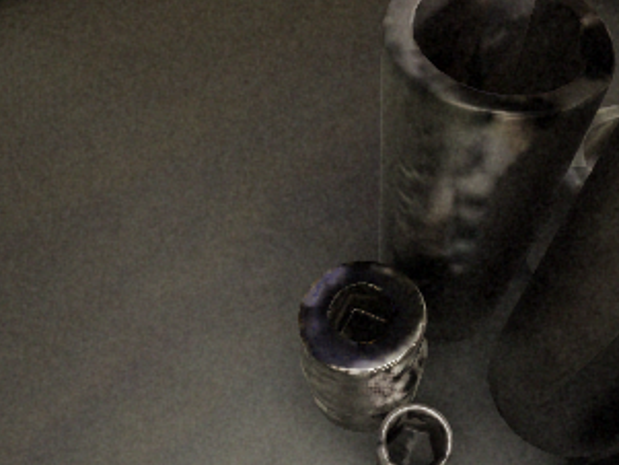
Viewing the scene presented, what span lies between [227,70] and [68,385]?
9.0 centimetres

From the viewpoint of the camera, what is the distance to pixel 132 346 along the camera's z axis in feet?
0.35

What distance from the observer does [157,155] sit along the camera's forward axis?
135mm

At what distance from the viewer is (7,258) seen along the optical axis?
122mm

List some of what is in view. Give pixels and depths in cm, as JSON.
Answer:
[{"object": "metal socket", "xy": [521, 89], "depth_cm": 7.0}]

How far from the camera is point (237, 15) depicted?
164 mm

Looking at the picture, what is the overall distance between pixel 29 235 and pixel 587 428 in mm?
119

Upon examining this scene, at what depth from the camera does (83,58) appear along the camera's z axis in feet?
0.52

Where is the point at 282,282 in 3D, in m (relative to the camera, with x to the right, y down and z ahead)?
(-0.004, 0.011, 0.112)

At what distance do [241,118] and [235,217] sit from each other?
0.103 ft

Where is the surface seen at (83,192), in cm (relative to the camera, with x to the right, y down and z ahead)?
(-4.9, -0.8, 13.1)

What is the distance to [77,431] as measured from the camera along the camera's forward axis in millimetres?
99

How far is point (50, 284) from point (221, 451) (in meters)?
0.05

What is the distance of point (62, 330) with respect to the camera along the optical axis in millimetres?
111

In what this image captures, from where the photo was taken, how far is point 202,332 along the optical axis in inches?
4.22
